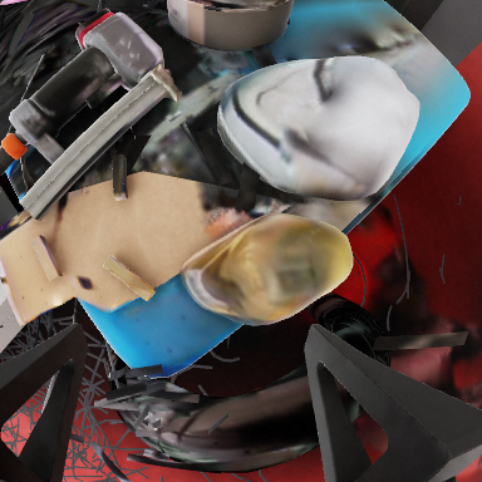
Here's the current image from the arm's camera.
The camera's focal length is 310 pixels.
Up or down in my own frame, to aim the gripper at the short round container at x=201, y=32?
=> Up.
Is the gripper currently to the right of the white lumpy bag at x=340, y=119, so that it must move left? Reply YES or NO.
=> NO.
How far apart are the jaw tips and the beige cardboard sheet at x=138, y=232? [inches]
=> 6.4 in.
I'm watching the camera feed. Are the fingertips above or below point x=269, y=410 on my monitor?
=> Above.
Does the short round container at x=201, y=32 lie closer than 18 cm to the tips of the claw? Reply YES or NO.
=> NO.
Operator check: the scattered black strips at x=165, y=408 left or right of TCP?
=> Left.
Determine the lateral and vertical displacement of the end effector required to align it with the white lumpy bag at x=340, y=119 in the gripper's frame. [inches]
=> Right by 4.6 in, then up by 3.0 in.
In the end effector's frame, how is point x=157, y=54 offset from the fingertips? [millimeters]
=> Left by 41 mm, then up by 132 mm, then forward by 217 mm.
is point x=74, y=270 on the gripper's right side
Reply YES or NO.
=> NO.
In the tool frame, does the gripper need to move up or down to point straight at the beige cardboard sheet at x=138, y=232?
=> Down.
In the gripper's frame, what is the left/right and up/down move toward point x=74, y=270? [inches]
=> Left by 4.4 in, then down by 2.0 in.
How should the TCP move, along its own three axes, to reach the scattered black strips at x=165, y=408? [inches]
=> Left by 1.5 in, then down by 7.6 in, then forward by 3.6 in.
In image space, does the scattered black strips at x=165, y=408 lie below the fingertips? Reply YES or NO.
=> YES.
